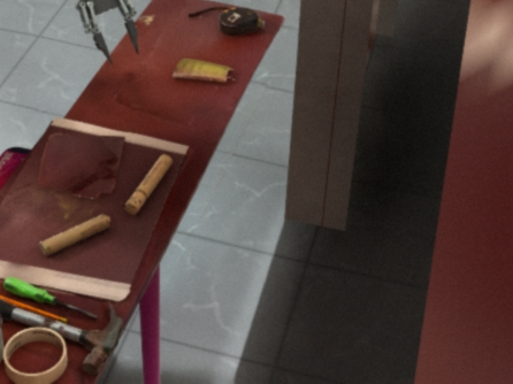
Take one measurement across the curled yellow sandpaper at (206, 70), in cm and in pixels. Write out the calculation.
Real span ≈ 10.4 cm
Opposite edges: (175, 67), (227, 73)
Span in the image = √((227 - 175)² + (73 - 67)²) = 52 px
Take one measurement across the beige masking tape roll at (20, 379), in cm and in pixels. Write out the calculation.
Real span ≈ 9.0 cm
Opposite edges: (3, 355), (66, 355)
Span in the image = 66 - 3 = 63 px
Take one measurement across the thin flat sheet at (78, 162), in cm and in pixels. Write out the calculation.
Real span ≈ 13.7 cm
Opposite edges: (42, 156), (117, 169)
Span in the image = √((117 - 42)² + (169 - 156)²) = 76 px
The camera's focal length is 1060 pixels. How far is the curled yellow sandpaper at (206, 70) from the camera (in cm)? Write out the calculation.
Depth = focal length × real span / span in the image = 1060 × 10.4 / 52 = 212.0 cm
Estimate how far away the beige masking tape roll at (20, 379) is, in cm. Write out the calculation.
Depth = focal length × real span / span in the image = 1060 × 9.0 / 63 = 151.4 cm
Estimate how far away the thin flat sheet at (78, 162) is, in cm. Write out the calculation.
Depth = focal length × real span / span in the image = 1060 × 13.7 / 76 = 191.1 cm
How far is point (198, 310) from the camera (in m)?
2.521
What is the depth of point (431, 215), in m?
2.794
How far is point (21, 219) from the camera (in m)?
1.756
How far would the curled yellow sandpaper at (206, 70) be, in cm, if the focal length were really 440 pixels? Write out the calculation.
Depth = focal length × real span / span in the image = 440 × 10.4 / 52 = 88.0 cm
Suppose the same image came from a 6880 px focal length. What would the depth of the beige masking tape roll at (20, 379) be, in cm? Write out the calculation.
Depth = focal length × real span / span in the image = 6880 × 9.0 / 63 = 982.9 cm
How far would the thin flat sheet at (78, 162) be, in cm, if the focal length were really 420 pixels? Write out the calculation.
Depth = focal length × real span / span in the image = 420 × 13.7 / 76 = 75.7 cm
